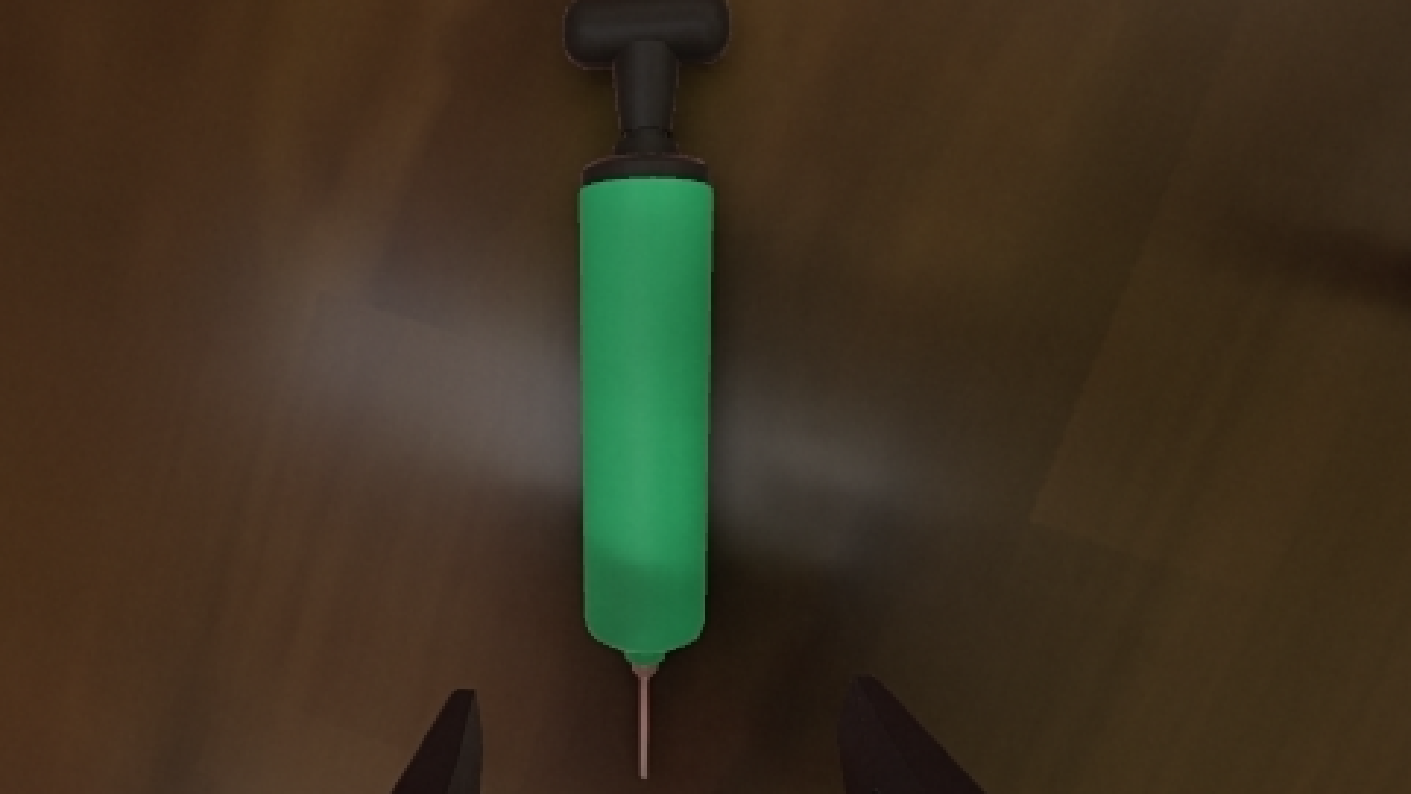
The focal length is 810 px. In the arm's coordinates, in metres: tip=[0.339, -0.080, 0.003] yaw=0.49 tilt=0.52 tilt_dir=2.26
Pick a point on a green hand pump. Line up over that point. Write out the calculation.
Green hand pump: pixel (622, 452)
Going straight down, the gripper lands at: (668, 587)
Offset right in the picture ~ -0.011 m
Offset up in the picture ~ 0.031 m
Picture right, in the arm's axes = (cos(yaw), sin(yaw)) = (cos(0.49), sin(0.49)) = (0.882, 0.471)
Picture up, in the arm's axes = (-sin(yaw), cos(yaw)) = (-0.471, 0.882)
Move = offset right * picture right + offset up * picture up = -0.011 * (0.882, 0.471) + 0.031 * (-0.471, 0.882) = (-0.024, 0.022) m
Target = tip + move = (0.339, -0.080) + (-0.024, 0.022) = (0.315, -0.058) m
Distance to move = sqrt((-0.024)**2 + 0.022**2) = 0.033 m
Already lined up (within 0.02 m)? 0.033 >= 0.02, so no
